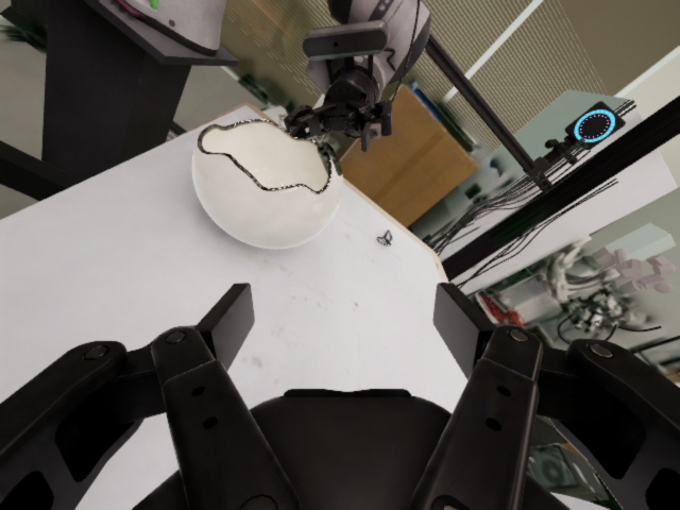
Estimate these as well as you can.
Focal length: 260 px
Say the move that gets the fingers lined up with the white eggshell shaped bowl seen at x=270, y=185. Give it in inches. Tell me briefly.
Approximately 3.4 in left and 1.5 in up.
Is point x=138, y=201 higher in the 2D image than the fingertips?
Yep.
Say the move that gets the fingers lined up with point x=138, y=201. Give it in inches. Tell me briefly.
Approximately 6.3 in left and 1.3 in up.
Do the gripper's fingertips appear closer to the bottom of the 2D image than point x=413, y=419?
Nope.
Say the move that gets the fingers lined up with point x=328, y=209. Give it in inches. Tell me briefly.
Approximately 0.5 in left and 0.9 in up.
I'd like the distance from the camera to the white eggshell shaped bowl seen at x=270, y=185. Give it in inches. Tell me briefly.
Somewhere near 12.2 in.
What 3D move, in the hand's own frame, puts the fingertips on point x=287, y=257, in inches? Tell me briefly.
Shift 2.3 in left, 1.3 in down and 5.6 in forward.
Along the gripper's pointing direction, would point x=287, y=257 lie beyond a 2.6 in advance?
Yep
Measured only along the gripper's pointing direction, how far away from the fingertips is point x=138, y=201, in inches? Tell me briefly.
Something like 3.4 in.
